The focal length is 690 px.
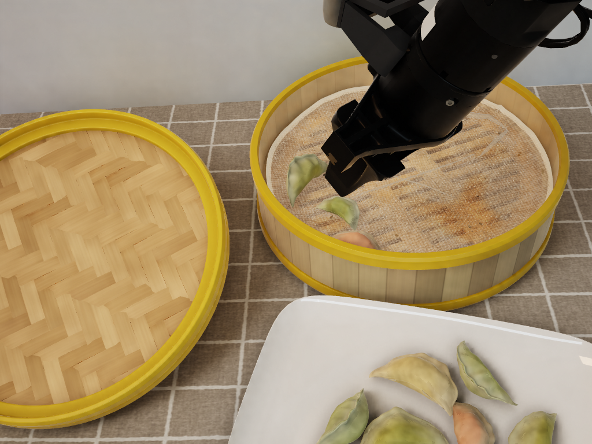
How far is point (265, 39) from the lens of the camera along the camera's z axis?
0.702 m

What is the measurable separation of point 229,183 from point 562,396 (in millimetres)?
350

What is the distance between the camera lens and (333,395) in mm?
498

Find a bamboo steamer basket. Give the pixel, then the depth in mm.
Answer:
(379, 278), 524 mm

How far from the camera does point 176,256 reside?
53.5cm

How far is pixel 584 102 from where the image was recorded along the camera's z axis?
0.718 m

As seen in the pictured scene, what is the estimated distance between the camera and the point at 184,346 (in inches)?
19.40

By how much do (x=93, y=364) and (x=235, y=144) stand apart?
0.937 ft

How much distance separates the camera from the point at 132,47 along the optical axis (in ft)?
2.325

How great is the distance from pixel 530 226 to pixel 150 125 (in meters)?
0.315

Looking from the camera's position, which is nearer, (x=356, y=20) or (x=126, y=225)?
(x=356, y=20)

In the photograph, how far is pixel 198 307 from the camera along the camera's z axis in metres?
0.508

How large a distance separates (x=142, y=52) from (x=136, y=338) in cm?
33.4

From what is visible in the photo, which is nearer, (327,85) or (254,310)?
(254,310)

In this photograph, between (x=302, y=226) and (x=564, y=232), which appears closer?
(x=302, y=226)

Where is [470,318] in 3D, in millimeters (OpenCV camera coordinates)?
(130, 72, 513)

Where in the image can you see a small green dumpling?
(340,423)

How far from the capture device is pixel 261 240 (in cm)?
61.4

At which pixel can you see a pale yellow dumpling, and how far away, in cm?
(432, 384), 47.2 cm

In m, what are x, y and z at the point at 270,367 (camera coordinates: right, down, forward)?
(-0.018, 0.106, 0.503)
